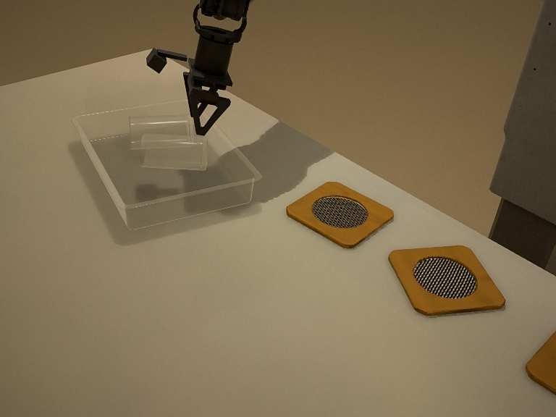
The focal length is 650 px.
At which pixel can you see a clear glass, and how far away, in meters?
(162,146), 1.156 meters

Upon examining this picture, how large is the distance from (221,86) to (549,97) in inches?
21.39

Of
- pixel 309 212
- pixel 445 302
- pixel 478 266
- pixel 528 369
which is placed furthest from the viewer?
pixel 309 212

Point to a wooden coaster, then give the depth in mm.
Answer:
(450,278), 1004 mm

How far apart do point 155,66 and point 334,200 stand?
1.260 ft

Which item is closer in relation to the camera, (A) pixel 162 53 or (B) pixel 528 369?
(B) pixel 528 369

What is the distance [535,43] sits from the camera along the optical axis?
3.436ft

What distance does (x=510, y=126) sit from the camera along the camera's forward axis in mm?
1133

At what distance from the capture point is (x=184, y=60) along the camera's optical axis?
1.054 meters

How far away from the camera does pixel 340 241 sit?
3.453 feet

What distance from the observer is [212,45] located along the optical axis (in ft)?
3.395

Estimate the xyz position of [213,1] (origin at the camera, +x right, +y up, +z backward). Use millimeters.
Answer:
(-99, 321, -1003)

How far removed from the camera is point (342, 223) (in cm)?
109.9

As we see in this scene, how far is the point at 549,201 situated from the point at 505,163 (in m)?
0.101

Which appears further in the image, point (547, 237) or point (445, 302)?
point (547, 237)

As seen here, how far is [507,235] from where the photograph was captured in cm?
123.8

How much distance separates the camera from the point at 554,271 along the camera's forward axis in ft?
4.225

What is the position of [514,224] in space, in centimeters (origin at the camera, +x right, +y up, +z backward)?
(44.6, -3.1, -121.9)

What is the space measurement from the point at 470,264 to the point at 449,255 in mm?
35
